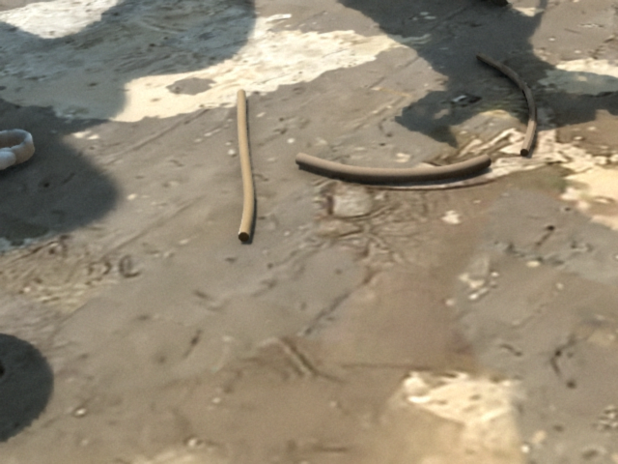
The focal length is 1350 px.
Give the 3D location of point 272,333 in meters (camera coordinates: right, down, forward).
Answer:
(-0.017, 0.047, 0.622)

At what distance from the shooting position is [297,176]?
0.762 meters

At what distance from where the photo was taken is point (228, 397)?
0.580 m

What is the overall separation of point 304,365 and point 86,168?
0.248 meters

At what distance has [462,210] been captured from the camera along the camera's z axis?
0.716m

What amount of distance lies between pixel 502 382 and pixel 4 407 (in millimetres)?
215

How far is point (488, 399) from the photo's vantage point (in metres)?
0.568

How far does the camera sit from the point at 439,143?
31.07 inches

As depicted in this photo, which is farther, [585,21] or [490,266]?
[585,21]

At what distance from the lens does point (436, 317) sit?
0.626 m

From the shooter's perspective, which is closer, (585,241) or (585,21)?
(585,241)

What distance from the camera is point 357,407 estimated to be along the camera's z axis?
0.568 m

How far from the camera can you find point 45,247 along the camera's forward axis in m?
0.706

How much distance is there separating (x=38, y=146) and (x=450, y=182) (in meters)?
0.255

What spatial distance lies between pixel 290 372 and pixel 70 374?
9.9cm

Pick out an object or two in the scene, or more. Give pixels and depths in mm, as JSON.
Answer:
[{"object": "curved brown rod", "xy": [525, 88], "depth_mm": 839}, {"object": "thin tan rod", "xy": [241, 94], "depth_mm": 855}]

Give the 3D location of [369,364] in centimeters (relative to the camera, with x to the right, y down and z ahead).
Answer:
(2.7, 5.9, 59.5)

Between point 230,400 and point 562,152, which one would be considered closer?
point 230,400
